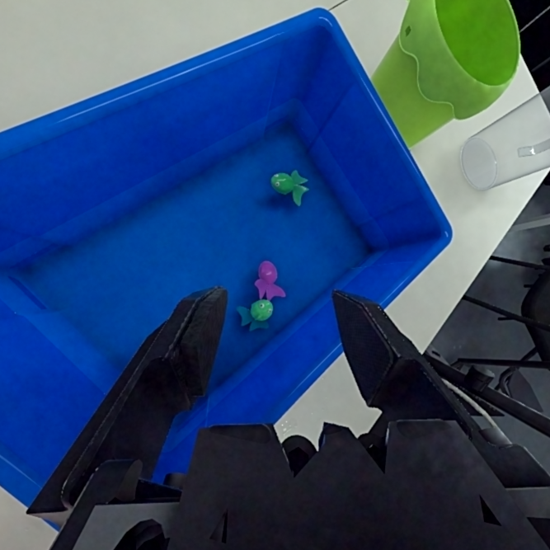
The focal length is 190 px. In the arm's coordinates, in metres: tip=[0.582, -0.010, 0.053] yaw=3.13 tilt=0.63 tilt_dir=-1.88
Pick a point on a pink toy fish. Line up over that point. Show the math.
Pink toy fish: pixel (270, 272)
Spot straight below the gripper: (262, 291)
Error right in the picture ≈ 0.006 m
Error up in the picture ≈ 0.016 m
Picture right, in the arm's axes = (cos(yaw), sin(yaw)) = (cos(3.13), sin(3.13)) = (-1.000, 0.012)
Picture up, in the arm's axes = (-sin(yaw), cos(yaw)) = (-0.012, -1.000)
Move = error right × picture right + error up × picture up = 0.006 × (-1.000, 0.012) + 0.016 × (-0.012, -1.000) = (-0.006, -0.016) m
Target = tip + move = (0.582, -0.010) + (-0.006, -0.016) = (0.576, -0.026) m
Length of the move = √((-0.006)² + (-0.016)²) = 0.017 m
Already lined up (within 0.02 m)? 0.017 < 0.02, so yes
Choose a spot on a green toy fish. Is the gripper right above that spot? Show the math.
Green toy fish: pixel (288, 183)
Spot straight below the gripper: (262, 291)
Error right in the picture ≈ 0.021 m
Error up in the picture ≈ 0.096 m
Picture right, in the arm's axes = (cos(yaw), sin(yaw)) = (cos(3.13), sin(3.13)) = (-1.000, 0.012)
Picture up, in the arm's axes = (-sin(yaw), cos(yaw)) = (-0.012, -1.000)
Move = error right × picture right + error up × picture up = 0.021 × (-1.000, 0.012) + 0.096 × (-0.012, -1.000) = (-0.022, -0.096) m
Target = tip + move = (0.582, -0.010) + (-0.022, -0.096) = (0.560, -0.106) m
Length of the move = √((-0.022)² + (-0.096)²) = 0.098 m
Lined up (within 0.02 m)? 0.098 ≥ 0.02, so no
